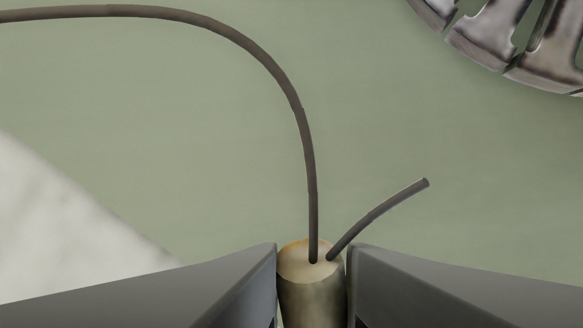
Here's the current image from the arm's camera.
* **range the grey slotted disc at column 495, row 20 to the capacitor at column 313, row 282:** 5.8 cm.
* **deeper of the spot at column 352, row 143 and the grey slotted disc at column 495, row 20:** The spot at column 352, row 143.
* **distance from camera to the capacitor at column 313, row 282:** 8.9 cm.
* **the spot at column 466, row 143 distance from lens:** 15.3 cm.
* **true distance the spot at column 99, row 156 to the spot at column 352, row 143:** 6.8 cm.
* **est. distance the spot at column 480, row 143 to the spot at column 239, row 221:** 6.8 cm.
